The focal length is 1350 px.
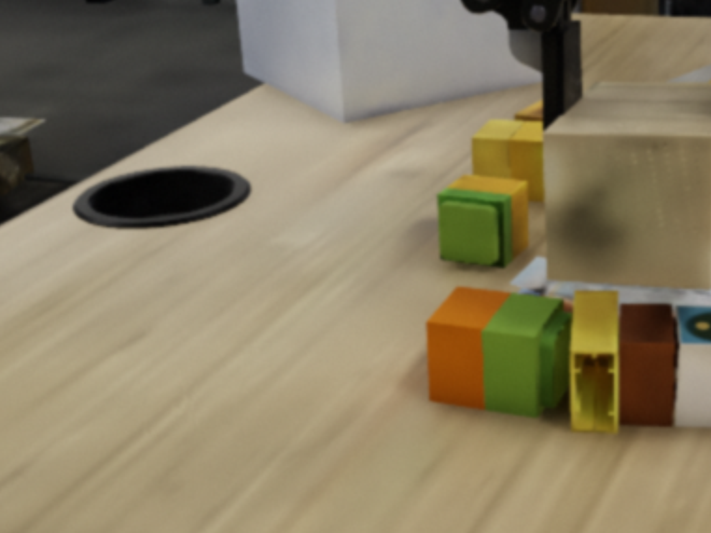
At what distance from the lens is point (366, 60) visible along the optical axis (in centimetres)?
81.6

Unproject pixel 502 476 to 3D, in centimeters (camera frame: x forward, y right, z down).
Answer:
(43.9, 4.8, 6.9)

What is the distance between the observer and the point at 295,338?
547 millimetres

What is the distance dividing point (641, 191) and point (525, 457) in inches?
3.82

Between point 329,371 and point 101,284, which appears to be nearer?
point 329,371

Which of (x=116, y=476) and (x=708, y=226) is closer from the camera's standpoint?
(x=708, y=226)

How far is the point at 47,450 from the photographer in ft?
1.559

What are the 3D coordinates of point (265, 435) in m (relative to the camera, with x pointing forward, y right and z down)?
(0.474, -0.032, 0.060)

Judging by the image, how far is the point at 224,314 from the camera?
0.574 m

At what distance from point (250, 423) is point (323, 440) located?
3.1cm

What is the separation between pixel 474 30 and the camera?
844mm

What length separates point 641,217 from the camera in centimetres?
42.5

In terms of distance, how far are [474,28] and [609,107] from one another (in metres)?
0.410

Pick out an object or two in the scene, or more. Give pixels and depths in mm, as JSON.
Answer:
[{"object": "wooden block", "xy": [674, 198], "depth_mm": 419}, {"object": "yellow green toy block", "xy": [478, 218], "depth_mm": 589}, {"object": "narrow yellow brick", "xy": [603, 368], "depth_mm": 500}]

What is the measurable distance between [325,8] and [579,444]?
1.394ft

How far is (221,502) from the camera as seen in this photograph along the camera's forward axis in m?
0.436

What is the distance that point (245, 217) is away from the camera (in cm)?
68.3

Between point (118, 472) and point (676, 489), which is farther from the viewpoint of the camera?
point (118, 472)
